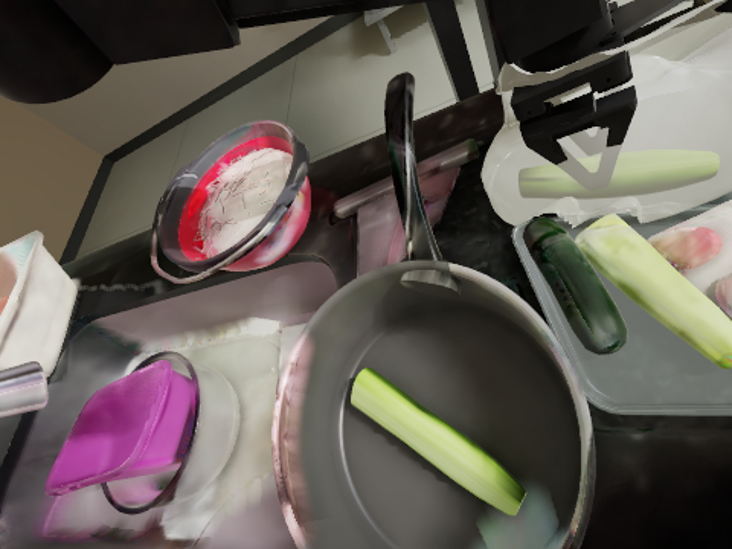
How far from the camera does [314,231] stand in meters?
0.469

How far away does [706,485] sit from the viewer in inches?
8.11

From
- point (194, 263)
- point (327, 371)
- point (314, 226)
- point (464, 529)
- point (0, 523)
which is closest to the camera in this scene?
point (464, 529)

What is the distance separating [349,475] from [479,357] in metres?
0.153

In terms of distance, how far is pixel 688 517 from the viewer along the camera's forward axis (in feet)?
0.672

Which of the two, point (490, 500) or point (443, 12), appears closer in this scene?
point (490, 500)

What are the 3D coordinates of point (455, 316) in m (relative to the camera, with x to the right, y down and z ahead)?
(0.082, 0.039, 0.325)

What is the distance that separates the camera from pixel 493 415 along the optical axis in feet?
0.907

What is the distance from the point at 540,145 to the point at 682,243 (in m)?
0.126

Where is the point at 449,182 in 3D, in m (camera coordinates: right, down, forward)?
(0.090, -0.099, 0.381)

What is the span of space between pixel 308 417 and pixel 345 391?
0.172 ft

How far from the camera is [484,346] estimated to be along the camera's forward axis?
301mm

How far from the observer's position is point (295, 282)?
0.551 metres

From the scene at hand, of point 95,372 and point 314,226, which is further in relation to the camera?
point 95,372

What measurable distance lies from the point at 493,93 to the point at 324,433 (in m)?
0.412

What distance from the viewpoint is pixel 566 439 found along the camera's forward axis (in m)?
0.247

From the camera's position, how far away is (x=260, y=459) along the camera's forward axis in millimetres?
554
